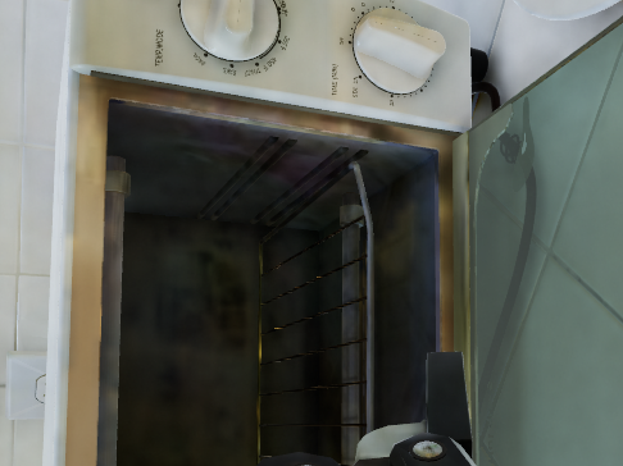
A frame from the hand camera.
Question: What depth would a depth sensor at the camera report for the oven rack at x=368, y=383?
1) 81.1 cm
2) 36.9 cm
Answer: 2

Question: How far does the camera sit from the surface at x=426, y=208?
1) 42.0 cm
2) 22.8 cm
Answer: 1

Question: Please tell me whether the surface at x=219, y=371 or the surface at x=98, y=311 is farther from the camera.
1) the surface at x=98, y=311
2) the surface at x=219, y=371
Answer: 2

Question: need distance the oven rack at x=368, y=383 to the surface at x=290, y=120
1) 12.4 cm
2) 6.4 cm
Answer: 1

Question: nearer the camera? the surface at x=226, y=215 or the surface at x=404, y=402
1) the surface at x=404, y=402
2) the surface at x=226, y=215
Answer: 1

Question: How far does the surface at x=158, y=195 lie from the point of view of this shot?
1) 35.0 cm
2) 73.6 cm
3) 106.7 cm
4) 50.8 cm
Answer: 4

Question: Please tell me the depth of the surface at x=290, y=120 as seen from the camera.
1) 21.7 cm
2) 66.9 cm
3) 38.1 cm
4) 12.4 cm
Answer: 3

Question: How much distance lies between the surface at x=98, y=311 and the surface at x=219, y=371, point to point?
1) 39.3 cm
2) 21.5 cm
Answer: 2

